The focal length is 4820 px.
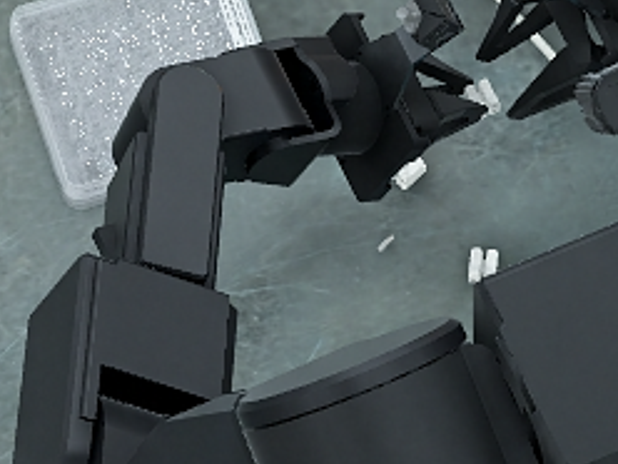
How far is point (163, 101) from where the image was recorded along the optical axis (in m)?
2.835

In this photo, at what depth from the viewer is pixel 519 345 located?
2.350 meters

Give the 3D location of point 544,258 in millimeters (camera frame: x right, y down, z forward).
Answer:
(115, 13, 2369)

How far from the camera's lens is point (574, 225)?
120.44 inches

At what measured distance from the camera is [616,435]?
232.9 cm

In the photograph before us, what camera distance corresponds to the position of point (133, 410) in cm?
270.7

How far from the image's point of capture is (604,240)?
2372 millimetres

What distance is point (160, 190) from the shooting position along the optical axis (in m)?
2.798

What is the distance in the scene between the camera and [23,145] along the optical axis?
3.094 m

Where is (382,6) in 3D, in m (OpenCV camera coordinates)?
(0.048, -0.146, 3.129)

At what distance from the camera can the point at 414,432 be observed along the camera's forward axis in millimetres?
2332

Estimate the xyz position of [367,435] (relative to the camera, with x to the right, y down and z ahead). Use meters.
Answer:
(0.028, 0.098, 2.328)
